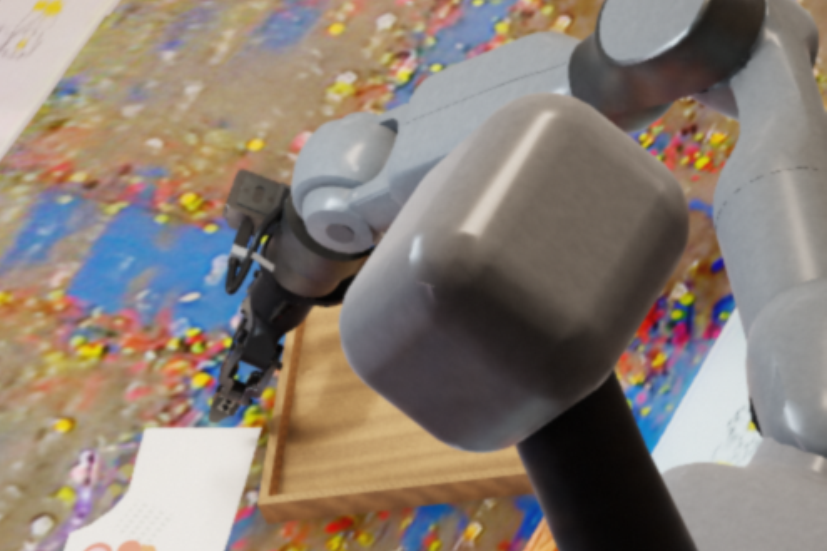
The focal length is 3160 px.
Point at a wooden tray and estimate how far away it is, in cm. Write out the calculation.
Pixel: (355, 500)
Endpoints: (271, 509), (526, 479)
Size in pixels = √((526 − 271)² + (509 − 479)²) = 257 px
Actual size ≈ 21.2 cm
Distance from the camera = focal length × actual size / size in pixels = 3160 × 21.2 / 257 = 260.7 cm
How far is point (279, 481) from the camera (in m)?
2.566
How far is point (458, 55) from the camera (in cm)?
285.2
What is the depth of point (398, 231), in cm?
156.4
